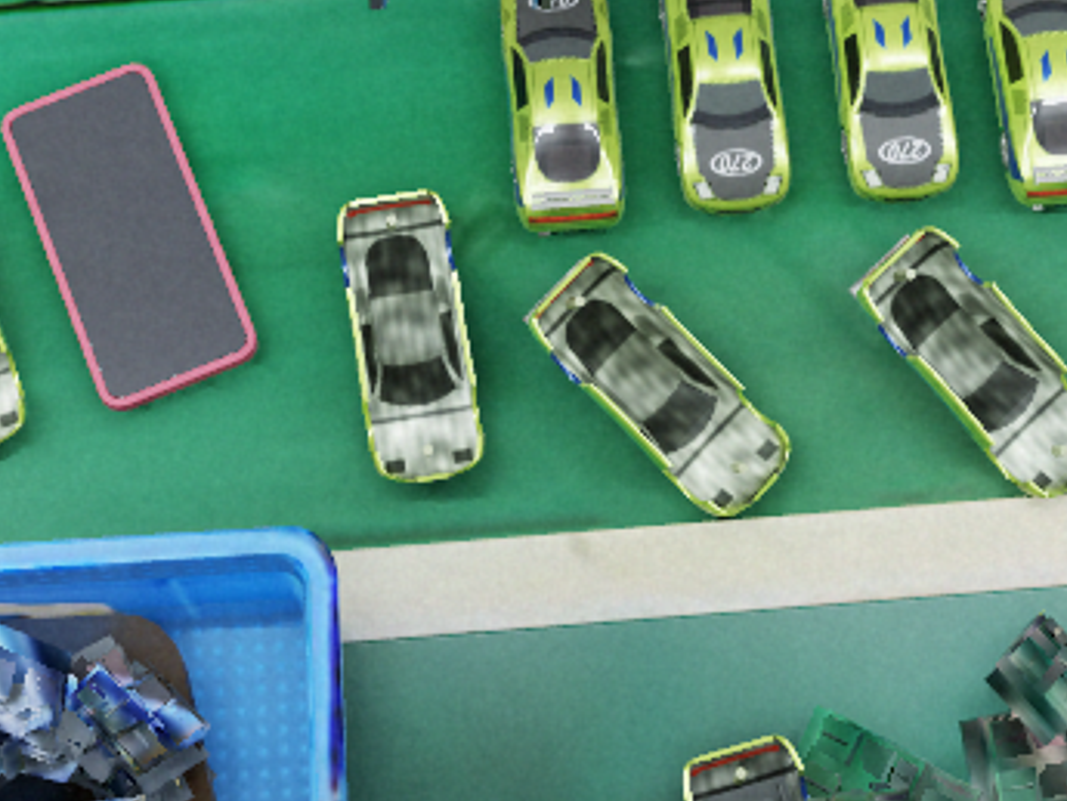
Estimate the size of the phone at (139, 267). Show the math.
True size ≈ 16.9 cm
Edges: (68, 87), (186, 385)
Apparent size = √((186 − 68)² + (385 − 87)²) = 321 px
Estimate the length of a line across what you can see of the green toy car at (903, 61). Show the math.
True size ≈ 5.4 cm
Edges: (835, 71), (943, 56)
Apparent size = √((943 − 835)² + (71 − 56)²) = 109 px
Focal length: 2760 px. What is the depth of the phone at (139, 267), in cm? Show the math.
Depth = focal length × true size / apparent size = 2760 × 16.9 / 321 = 145.3 cm
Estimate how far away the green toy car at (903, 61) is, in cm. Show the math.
Depth = focal length × true size / apparent size = 2760 × 5.4 / 109 = 136.7 cm
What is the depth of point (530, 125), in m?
1.37
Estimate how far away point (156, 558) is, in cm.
124.8
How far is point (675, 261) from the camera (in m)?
1.38
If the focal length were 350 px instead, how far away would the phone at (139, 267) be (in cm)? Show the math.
Depth = focal length × true size / apparent size = 350 × 16.9 / 321 = 18.4 cm
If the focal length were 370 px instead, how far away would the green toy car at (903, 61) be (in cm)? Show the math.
Depth = focal length × true size / apparent size = 370 × 5.4 / 109 = 18.3 cm
